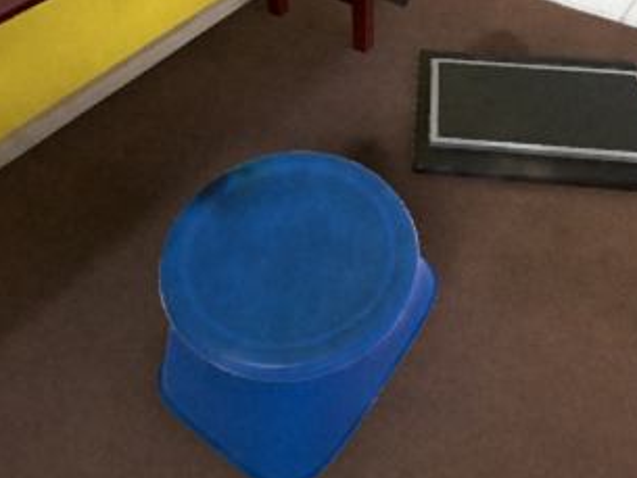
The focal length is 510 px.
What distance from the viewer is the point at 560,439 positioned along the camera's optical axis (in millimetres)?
644

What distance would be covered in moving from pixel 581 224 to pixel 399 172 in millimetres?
321

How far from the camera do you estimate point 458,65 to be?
1026 millimetres

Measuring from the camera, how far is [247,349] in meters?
0.504

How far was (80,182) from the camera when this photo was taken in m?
0.947

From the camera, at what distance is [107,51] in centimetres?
105.3

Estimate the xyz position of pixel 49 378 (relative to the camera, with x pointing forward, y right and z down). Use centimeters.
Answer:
(75.3, -35.7, 18.4)

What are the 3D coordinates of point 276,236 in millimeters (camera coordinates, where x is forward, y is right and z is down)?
(584, -39, -7)

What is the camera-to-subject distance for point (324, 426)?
0.599 m

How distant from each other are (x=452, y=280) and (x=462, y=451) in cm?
24.2

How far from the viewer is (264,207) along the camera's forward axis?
60.5 cm

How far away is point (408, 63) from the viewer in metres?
1.066
